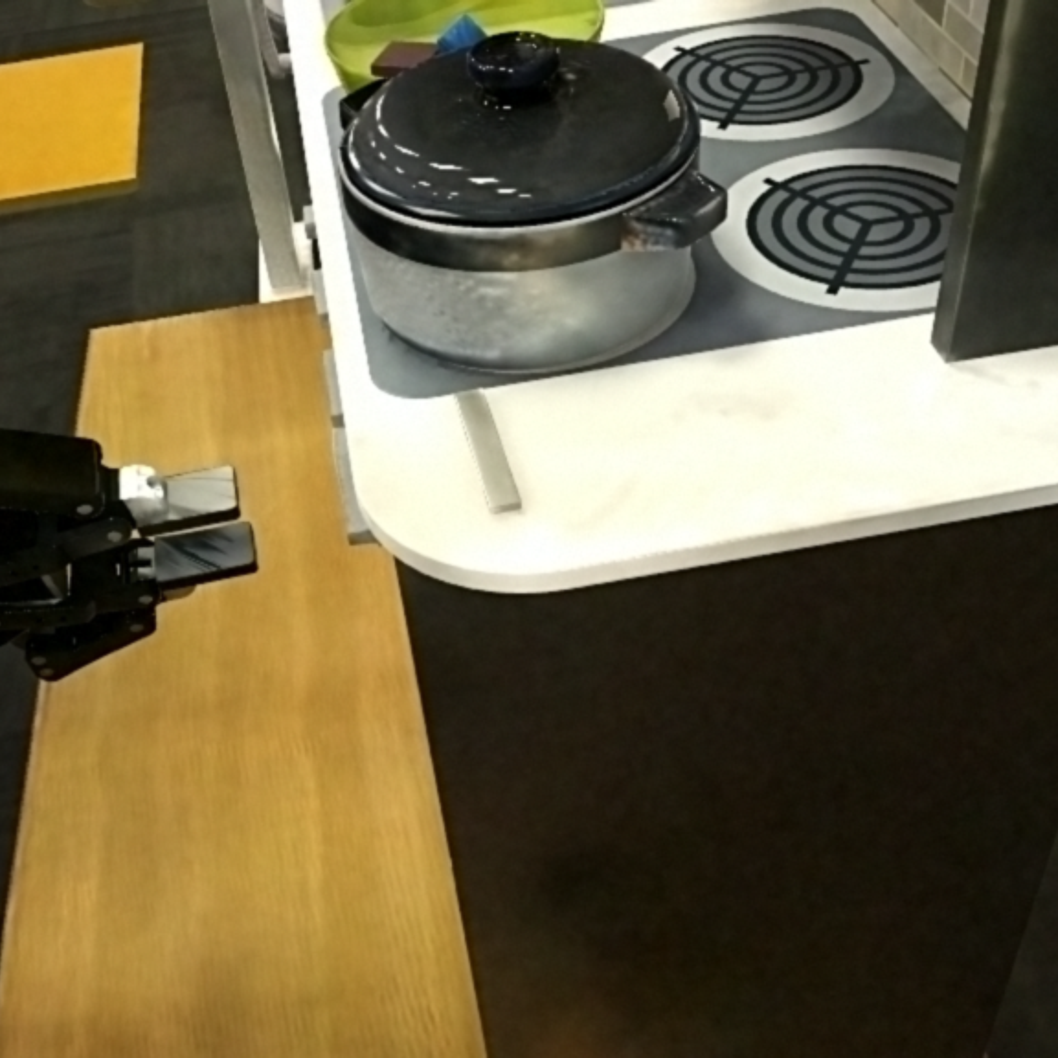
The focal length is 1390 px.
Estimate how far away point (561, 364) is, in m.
0.473
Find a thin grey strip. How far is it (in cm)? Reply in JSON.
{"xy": [476, 405], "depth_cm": 46.1}
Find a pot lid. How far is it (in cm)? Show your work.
Position in the image: (616, 144)
Opposite edges: (345, 129), (701, 129)
Size in pixels = 701 - 345 = 356 px
True size ≈ 12.0 cm
Depth = focal length · true size / size in pixels = 1390 · 12.0 / 356 = 46.9 cm
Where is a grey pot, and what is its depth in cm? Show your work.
Position in the image: (596, 259)
Opposite edges: (360, 261), (690, 254)
Size in pixels = √((690 - 360)² + (261 - 254)²) = 330 px
True size ≈ 11.3 cm
Depth = focal length · true size / size in pixels = 1390 · 11.3 / 330 = 47.6 cm
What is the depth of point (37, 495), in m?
0.474
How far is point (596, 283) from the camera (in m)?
0.451
